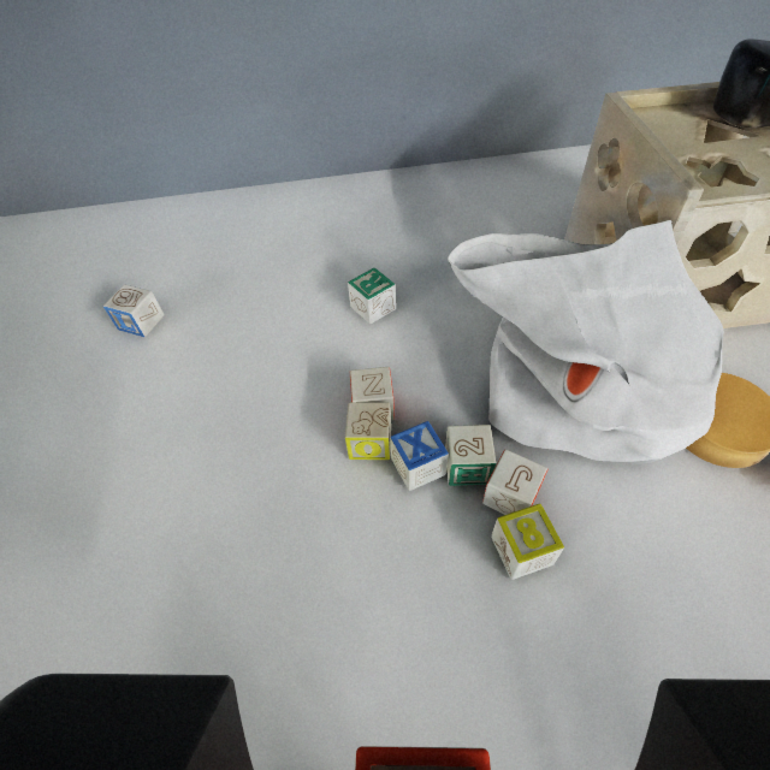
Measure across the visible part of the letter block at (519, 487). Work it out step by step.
Physical span: about 3.0 cm
Edge pixels: (491, 475), (536, 495)
Span in the image = sqrt((536 - 491)^2 + (495 - 475)^2) = 49 px
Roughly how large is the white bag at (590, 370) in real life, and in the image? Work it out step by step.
Physical span: about 15.1 cm
Edge pixels: (581, 244), (597, 460)
Span in the image = sqrt((597 - 581)^2 + (460 - 244)^2) = 217 px
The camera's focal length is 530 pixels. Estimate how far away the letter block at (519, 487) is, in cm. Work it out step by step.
Depth = focal length * physical span / span in the image = 530 * 3.0 / 49 = 32.4 cm
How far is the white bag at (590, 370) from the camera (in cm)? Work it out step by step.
Depth = focal length * physical span / span in the image = 530 * 15.1 / 217 = 36.9 cm
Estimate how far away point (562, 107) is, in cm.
59.4
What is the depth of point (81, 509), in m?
0.367
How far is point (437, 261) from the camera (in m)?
0.514
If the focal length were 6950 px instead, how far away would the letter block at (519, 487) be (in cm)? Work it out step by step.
Depth = focal length * physical span / span in the image = 6950 * 3.0 / 49 = 425.5 cm
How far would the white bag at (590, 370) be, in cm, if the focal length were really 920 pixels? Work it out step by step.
Depth = focal length * physical span / span in the image = 920 * 15.1 / 217 = 64.0 cm
